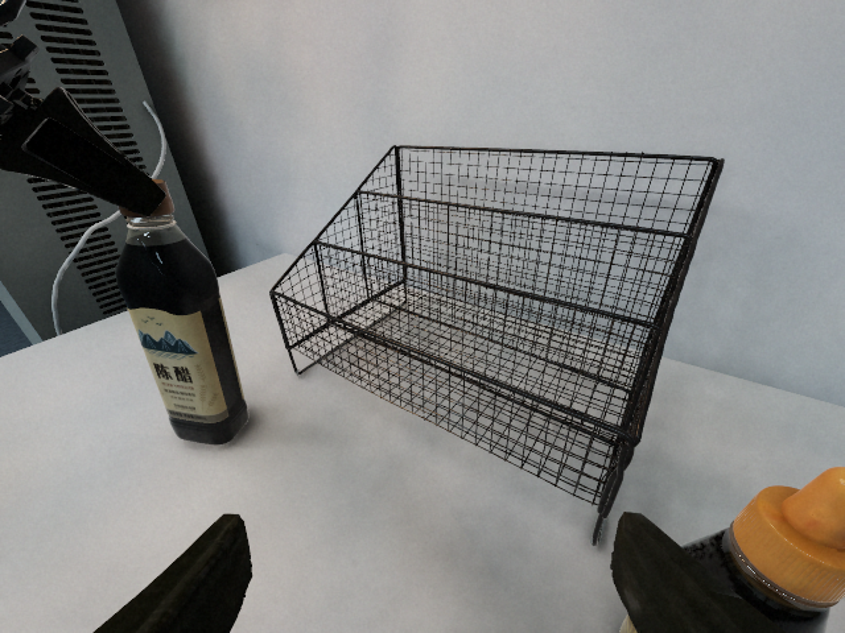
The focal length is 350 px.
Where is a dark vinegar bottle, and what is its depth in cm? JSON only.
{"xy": [161, 256], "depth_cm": 26.3}
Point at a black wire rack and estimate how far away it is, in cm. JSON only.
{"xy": [635, 402], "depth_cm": 25.7}
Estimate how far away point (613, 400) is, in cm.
38.6
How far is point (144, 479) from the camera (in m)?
0.32
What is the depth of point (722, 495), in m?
0.29
